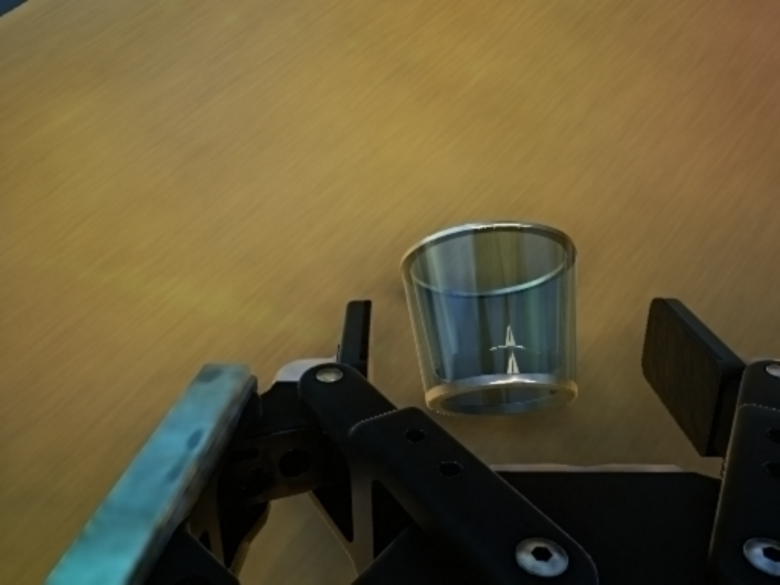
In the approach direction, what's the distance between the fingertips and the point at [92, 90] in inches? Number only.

4.2

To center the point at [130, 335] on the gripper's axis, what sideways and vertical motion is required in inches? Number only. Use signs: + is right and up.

(-4.4, -0.6)

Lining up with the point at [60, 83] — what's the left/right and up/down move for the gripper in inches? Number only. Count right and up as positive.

(-6.4, 2.0)

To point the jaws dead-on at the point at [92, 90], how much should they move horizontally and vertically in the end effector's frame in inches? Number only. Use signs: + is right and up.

(-5.8, 1.9)

